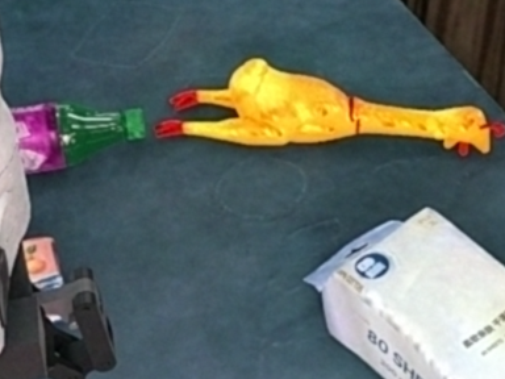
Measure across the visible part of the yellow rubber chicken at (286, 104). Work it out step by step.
Actual size ≈ 31.6 cm
Edge pixels: (178, 95), (485, 121)
Size in the image = sqrt((485 - 178)^2 + (121 - 95)^2) = 308 px
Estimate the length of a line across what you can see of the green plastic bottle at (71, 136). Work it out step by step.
Actual size ≈ 6.0 cm
Edge pixels: (66, 101), (75, 164)
Size in the image = sqrt((75 - 66)^2 + (164 - 101)^2) = 64 px
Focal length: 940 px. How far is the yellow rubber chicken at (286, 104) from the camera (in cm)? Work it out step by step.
Distance from the camera = focal length * actual size / size in the image = 940 * 31.6 / 308 = 96.4 cm
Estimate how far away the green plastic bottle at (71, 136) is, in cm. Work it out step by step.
Distance from the camera = focal length * actual size / size in the image = 940 * 6.0 / 64 = 88.1 cm
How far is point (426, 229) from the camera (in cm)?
75.7
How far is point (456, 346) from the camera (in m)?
0.667
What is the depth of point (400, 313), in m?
0.688
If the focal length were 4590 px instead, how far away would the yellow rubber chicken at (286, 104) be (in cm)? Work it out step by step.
Distance from the camera = focal length * actual size / size in the image = 4590 * 31.6 / 308 = 470.9 cm
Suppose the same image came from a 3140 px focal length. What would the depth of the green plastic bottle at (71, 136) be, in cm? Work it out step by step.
Distance from the camera = focal length * actual size / size in the image = 3140 * 6.0 / 64 = 294.4 cm
